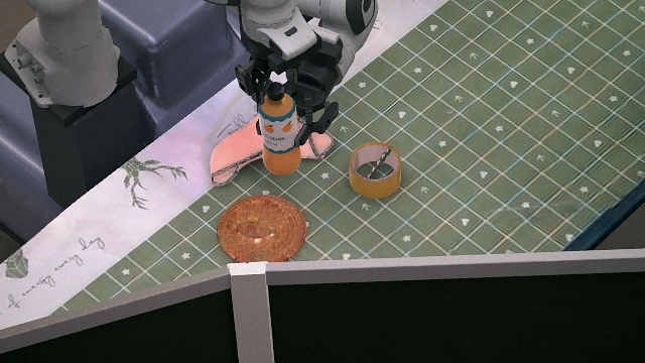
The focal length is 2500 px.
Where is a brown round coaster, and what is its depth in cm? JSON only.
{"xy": [267, 221], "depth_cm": 433.0}
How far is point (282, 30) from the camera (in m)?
3.973
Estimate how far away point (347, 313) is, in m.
3.093
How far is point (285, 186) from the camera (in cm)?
438.4
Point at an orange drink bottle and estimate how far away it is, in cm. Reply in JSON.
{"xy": [281, 131], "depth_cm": 419.0}
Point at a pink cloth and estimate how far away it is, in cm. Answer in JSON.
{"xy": [243, 138], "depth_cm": 443.3}
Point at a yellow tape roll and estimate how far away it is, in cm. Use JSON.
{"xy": [375, 186], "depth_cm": 433.1}
